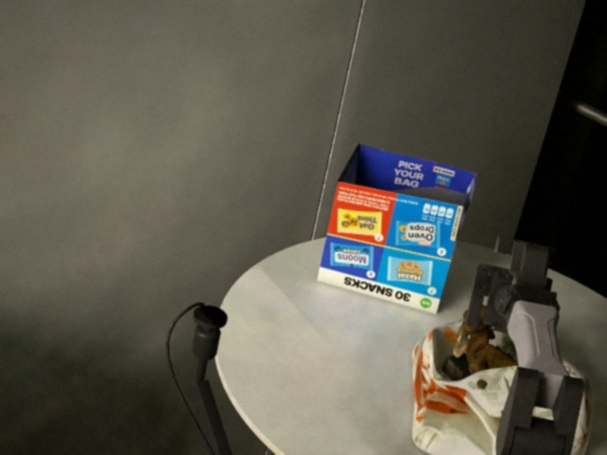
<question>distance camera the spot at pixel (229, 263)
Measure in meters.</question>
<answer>Roughly 3.0 m.</answer>
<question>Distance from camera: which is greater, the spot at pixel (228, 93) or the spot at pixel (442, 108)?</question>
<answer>The spot at pixel (442, 108), it's more distant.</answer>
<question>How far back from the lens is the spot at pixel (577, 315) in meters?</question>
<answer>Depth: 2.7 m.</answer>
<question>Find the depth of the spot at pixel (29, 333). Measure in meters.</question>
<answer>2.6 m, roughly.</answer>
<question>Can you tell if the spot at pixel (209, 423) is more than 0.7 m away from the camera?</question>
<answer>Yes</answer>
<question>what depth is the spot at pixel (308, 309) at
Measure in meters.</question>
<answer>Maybe 2.6 m.</answer>
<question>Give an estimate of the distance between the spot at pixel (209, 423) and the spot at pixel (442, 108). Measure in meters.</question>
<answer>roughly 1.8 m</answer>
